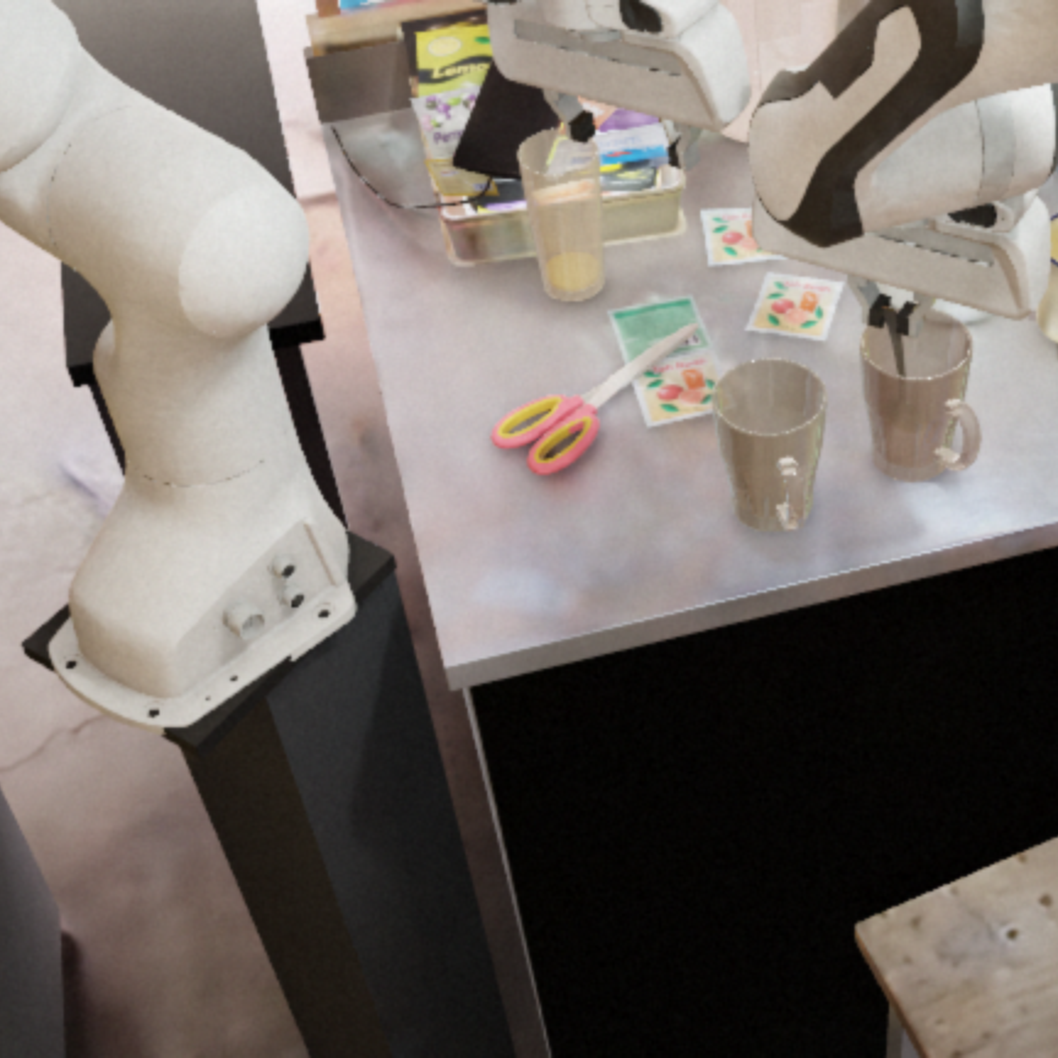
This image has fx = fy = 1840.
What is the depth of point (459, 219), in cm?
154.1
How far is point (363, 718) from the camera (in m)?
1.412
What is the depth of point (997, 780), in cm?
160.1
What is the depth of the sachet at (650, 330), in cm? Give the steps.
True size: about 7.2 cm
Opposite edges: (617, 337), (702, 321)
Size in the image = sqrt((702 - 617)^2 + (337 - 321)^2) = 86 px
Distance = focal length * true size / size in the image = 1840 * 7.2 / 86 = 154.0 cm
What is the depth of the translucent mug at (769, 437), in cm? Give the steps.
True size: about 12.7 cm
Opposite edges: (769, 357), (769, 531)
Size in the image = 531 - 357 = 174 px
Distance = focal length * true size / size in the image = 1840 * 12.7 / 174 = 134.3 cm
